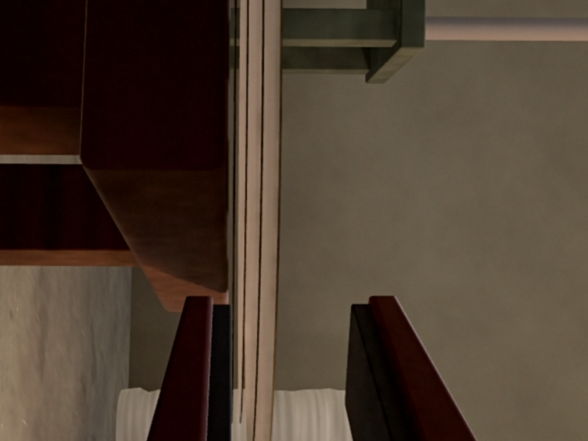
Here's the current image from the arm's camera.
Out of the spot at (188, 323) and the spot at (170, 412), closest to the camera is the spot at (170, 412).
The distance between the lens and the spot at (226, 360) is 5 inches.
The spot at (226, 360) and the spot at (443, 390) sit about 1 inch from each other.
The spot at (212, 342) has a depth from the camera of 5 inches.
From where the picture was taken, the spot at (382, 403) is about 4 inches away.
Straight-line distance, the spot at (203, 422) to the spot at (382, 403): 1 inch.
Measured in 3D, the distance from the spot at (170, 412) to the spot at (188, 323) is 1 inch.
